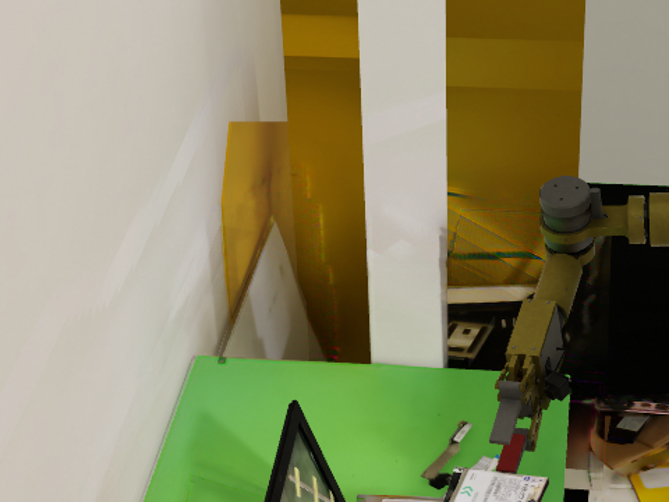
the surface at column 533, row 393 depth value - 6.6 feet
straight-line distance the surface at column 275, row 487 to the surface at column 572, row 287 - 1.6 feet
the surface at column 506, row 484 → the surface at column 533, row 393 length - 0.5 feet
